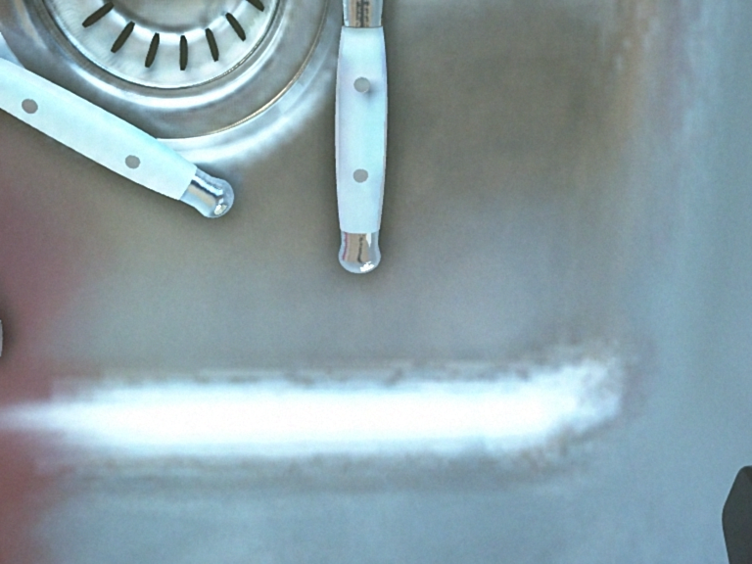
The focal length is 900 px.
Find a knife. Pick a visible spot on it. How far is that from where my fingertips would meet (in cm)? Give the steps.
Where the fingertips would meet: at (354, 491), depth ~ 10.4 cm
Knife: at (359, 238), depth ~ 31.3 cm
Forward = object depth - fingertip depth = 31.3 - 10.4 = 20.9 cm
Right of the fingertips ~ -0.3 cm
Down from the fingertips ~ -3.9 cm
Distance = sqrt(forward**2 + right**2 + down**2) = sqrt(20.9**2 + (-0.3)**2 + (-3.9)**2) = 21.3 cm
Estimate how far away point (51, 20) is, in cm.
30.1
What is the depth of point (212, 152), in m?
0.313
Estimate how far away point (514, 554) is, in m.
0.302
